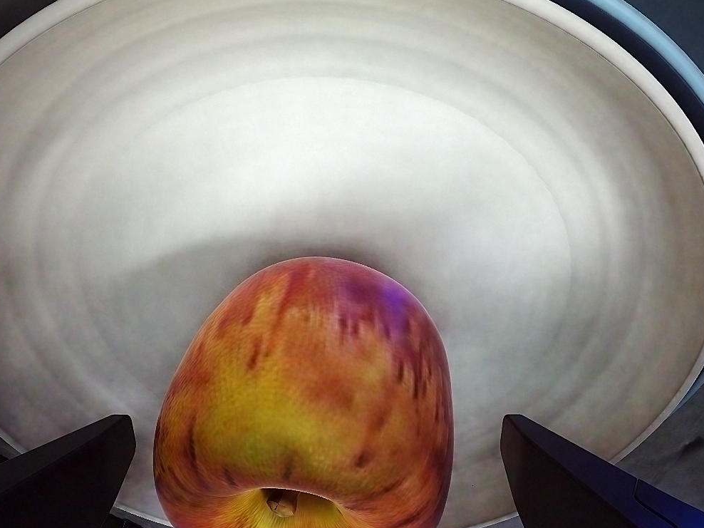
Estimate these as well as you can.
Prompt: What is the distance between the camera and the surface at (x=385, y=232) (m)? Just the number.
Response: 0.141

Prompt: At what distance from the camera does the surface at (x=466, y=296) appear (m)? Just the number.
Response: 0.155

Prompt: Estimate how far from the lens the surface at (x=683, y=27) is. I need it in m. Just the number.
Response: 0.839

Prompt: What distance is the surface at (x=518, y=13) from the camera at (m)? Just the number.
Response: 0.091

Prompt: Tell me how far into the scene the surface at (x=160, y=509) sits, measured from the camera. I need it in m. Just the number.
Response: 0.190

